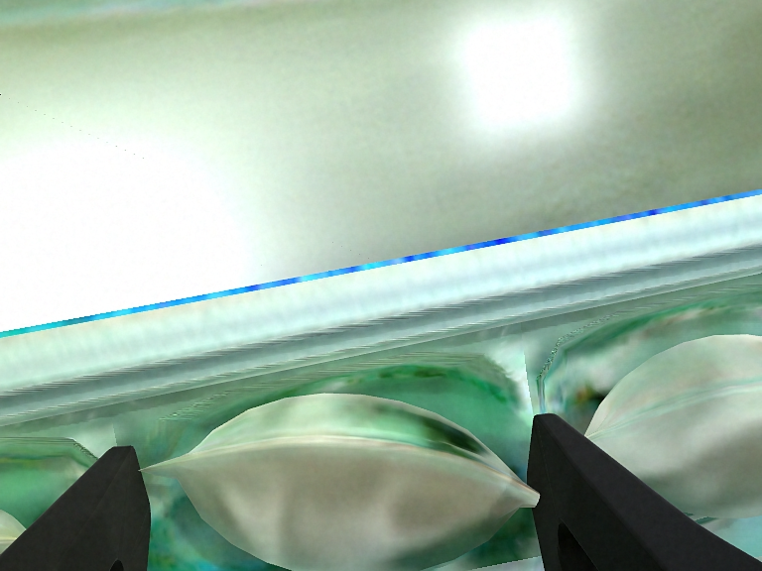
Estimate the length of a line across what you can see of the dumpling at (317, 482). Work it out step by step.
Actual size ≈ 4.7 cm
Edges: (178, 482), (523, 482)
Apparent size = 523 − 178 = 345 px
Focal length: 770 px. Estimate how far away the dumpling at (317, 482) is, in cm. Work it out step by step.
Distance = focal length × actual size ÷ apparent size = 770 × 4.7 ÷ 345 = 10.5 cm
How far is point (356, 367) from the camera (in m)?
0.12
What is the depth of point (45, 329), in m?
0.10
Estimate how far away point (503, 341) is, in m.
0.12
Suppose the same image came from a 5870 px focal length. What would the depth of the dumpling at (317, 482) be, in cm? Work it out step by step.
Distance = focal length × actual size ÷ apparent size = 5870 × 4.7 ÷ 345 = 80.0 cm
